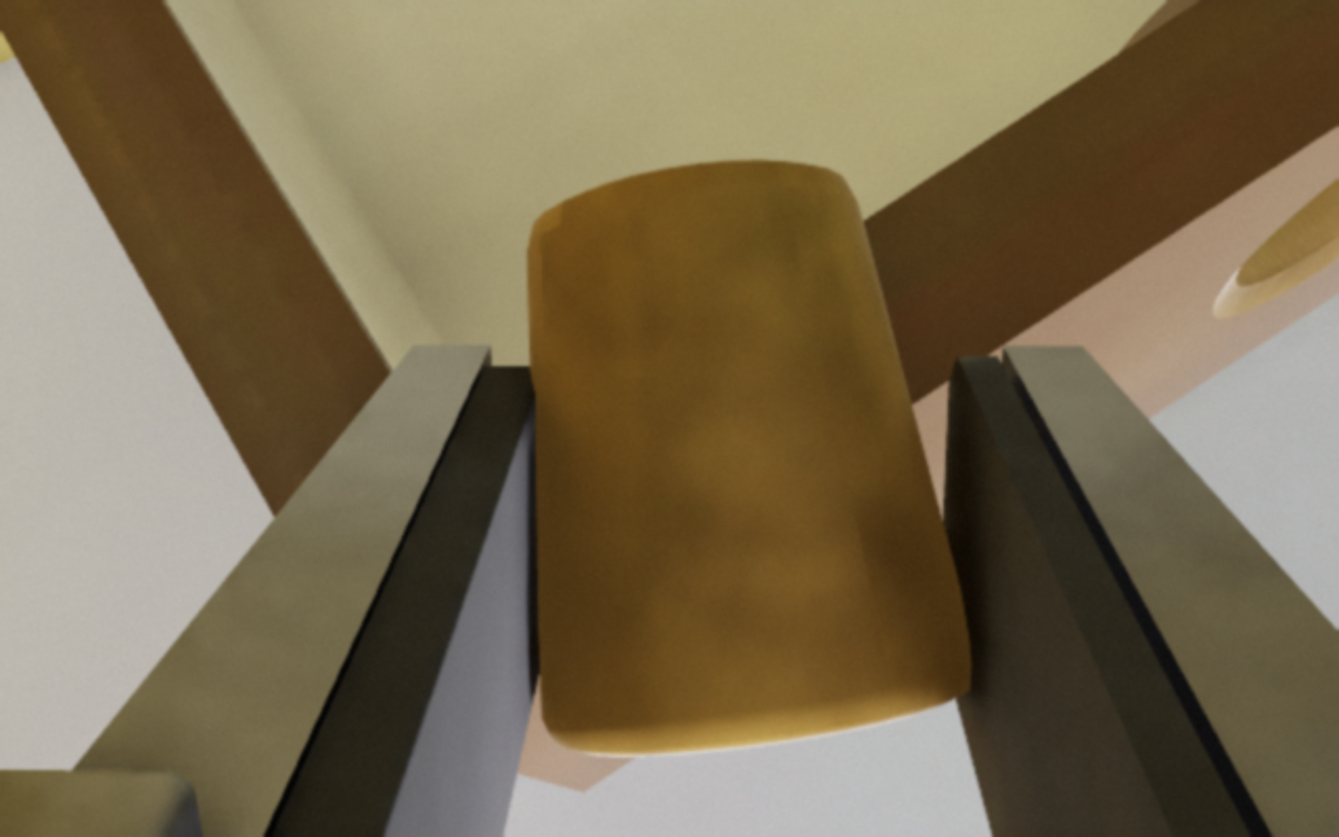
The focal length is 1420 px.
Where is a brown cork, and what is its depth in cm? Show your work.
Location: (689, 438)
Edge pixels: (698, 163), (763, 744)
Size in the image = √((763 − 698)² + (744 − 163)²) = 585 px
Actual size ≈ 2.6 cm
Distance from the camera = focal length × actual size / size in the image = 1420 × 2.6 / 585 = 6.3 cm
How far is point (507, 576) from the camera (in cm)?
6.1
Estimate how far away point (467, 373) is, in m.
0.071
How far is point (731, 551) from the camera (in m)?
0.062
